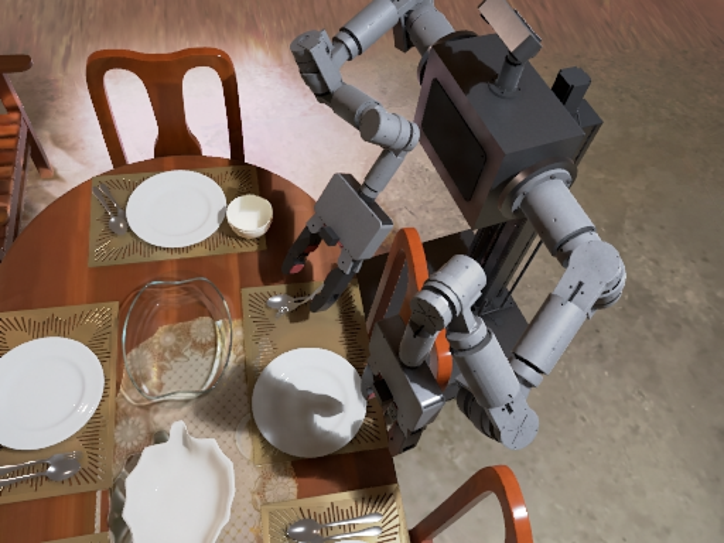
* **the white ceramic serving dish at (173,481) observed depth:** 1.30 m
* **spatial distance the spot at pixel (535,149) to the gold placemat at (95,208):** 1.16 m
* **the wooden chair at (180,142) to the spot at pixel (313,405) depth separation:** 0.36 m
